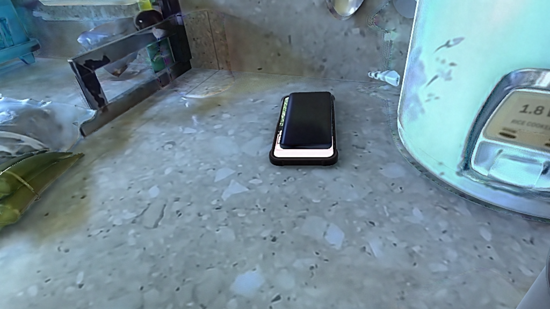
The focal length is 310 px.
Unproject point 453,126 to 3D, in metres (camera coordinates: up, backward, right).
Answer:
(0.025, -0.267, 0.155)

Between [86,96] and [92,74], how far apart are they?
0.036 meters

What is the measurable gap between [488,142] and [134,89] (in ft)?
1.708

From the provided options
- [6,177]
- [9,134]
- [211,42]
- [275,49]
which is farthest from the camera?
[211,42]

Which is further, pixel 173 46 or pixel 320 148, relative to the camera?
pixel 173 46

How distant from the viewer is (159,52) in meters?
0.613

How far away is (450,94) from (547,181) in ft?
0.310

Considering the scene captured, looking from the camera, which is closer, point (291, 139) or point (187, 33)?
point (291, 139)

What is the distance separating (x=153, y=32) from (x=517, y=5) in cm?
52.3

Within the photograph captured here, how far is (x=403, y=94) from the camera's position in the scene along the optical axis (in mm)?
338

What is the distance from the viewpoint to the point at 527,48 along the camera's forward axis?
0.202 m

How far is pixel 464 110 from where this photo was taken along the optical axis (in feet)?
0.828

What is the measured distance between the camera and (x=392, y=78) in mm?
390

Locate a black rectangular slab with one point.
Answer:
(306, 119)

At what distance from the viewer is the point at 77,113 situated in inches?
18.17

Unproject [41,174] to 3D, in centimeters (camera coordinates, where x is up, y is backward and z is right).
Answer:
(-2.4, -36.6, -27.9)

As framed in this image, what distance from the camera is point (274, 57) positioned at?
1.899 feet

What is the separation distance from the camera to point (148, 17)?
1.880 feet
